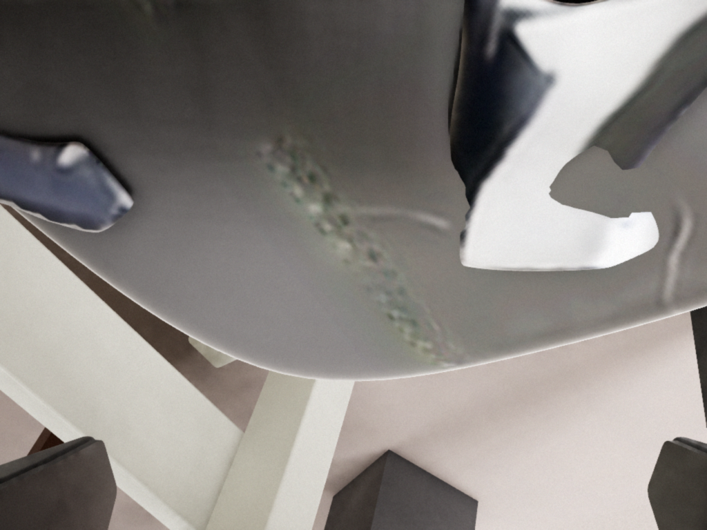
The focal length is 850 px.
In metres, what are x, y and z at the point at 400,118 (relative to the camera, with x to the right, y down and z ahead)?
(0.012, -0.037, 0.212)

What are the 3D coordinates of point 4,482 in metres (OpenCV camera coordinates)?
(-0.035, 0.022, 0.084)

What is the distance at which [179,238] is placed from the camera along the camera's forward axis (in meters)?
0.250

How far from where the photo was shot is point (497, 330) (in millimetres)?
245

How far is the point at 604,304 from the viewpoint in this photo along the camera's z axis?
23.1 centimetres

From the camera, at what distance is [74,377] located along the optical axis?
1.975 ft

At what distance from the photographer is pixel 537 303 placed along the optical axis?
23.6 centimetres

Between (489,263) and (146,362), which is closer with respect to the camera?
(489,263)

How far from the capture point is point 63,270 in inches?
24.84

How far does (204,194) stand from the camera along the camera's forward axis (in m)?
0.239

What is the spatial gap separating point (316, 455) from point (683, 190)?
0.496 m

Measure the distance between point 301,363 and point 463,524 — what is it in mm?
851

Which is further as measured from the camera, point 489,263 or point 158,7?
point 489,263

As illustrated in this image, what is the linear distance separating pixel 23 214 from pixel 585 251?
0.169 m

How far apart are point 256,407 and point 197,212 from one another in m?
0.507

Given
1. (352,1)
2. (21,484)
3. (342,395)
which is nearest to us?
(21,484)

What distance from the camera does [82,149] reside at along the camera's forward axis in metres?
0.231

